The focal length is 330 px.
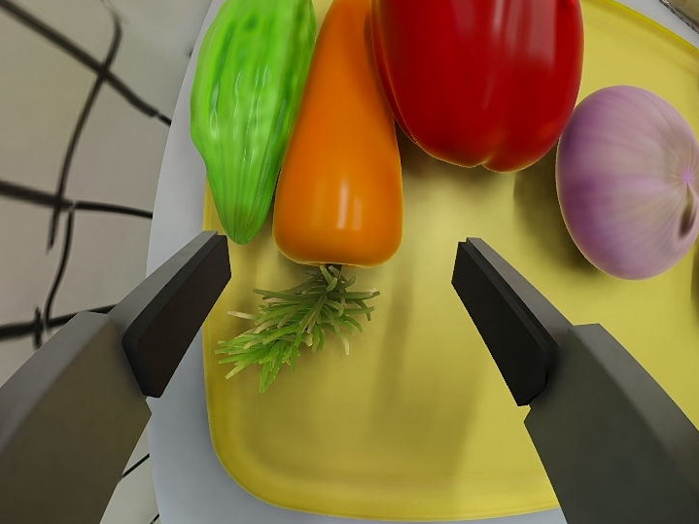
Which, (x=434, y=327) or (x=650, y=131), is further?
(x=434, y=327)

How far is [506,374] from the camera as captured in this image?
52 millimetres

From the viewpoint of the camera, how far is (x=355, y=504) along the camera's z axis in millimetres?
134

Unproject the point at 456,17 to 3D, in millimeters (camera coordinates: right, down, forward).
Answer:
(29, -65, 69)

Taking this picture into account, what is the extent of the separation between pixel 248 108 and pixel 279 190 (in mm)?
30

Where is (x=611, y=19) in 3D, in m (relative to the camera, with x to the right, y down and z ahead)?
(0.172, -0.155, 0.125)

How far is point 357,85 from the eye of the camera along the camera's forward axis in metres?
0.106

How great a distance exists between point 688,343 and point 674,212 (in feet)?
0.456

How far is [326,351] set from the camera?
5.69 inches

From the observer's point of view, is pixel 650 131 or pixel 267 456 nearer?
pixel 650 131

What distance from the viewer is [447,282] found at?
0.461 feet

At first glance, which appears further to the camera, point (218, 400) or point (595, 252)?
point (218, 400)

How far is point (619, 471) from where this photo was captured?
0.024 metres

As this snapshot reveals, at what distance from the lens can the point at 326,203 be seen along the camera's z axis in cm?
9.8

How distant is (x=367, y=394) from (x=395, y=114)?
11.9 centimetres

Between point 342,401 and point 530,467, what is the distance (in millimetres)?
111

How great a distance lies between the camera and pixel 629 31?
125 millimetres

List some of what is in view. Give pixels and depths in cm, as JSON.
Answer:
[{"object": "purple onion", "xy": [651, 216], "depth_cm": 7.7}, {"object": "orange carrot", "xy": [320, 189], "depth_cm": 9.8}, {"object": "green bitter gourd", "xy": [242, 129], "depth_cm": 9.7}]
